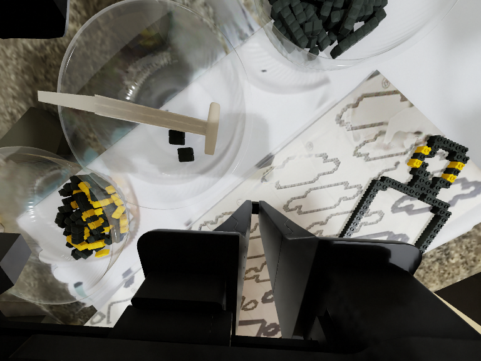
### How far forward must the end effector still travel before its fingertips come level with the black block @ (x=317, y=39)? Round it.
8 cm.

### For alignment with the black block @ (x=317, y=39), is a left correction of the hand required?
Nope.

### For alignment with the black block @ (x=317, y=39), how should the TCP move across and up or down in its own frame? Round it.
Right: 6 cm, up: 14 cm.

